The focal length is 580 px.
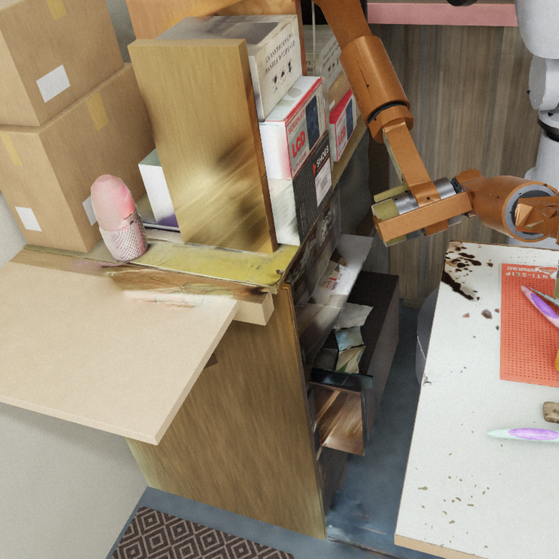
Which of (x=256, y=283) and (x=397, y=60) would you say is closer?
(x=256, y=283)

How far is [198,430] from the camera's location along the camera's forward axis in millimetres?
1333

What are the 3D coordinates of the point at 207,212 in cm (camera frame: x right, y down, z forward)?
(-12.1, -11.1, 96.9)

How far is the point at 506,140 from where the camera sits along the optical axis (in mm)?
1618

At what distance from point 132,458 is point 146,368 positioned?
854mm

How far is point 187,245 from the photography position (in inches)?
40.42

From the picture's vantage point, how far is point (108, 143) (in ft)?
3.465

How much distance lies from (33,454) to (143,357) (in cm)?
54.8

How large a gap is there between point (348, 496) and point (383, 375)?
1.292 feet

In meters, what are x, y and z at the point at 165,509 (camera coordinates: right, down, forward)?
(-0.312, 0.630, 1.589)

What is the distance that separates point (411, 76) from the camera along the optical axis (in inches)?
62.34

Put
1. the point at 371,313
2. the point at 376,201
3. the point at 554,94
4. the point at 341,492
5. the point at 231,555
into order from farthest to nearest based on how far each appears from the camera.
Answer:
1. the point at 341,492
2. the point at 231,555
3. the point at 371,313
4. the point at 554,94
5. the point at 376,201

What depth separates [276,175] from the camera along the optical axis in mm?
907

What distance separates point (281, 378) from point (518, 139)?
3.332 feet

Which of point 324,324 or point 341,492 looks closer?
point 324,324

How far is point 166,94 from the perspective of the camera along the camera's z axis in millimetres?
845

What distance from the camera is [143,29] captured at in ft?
3.396
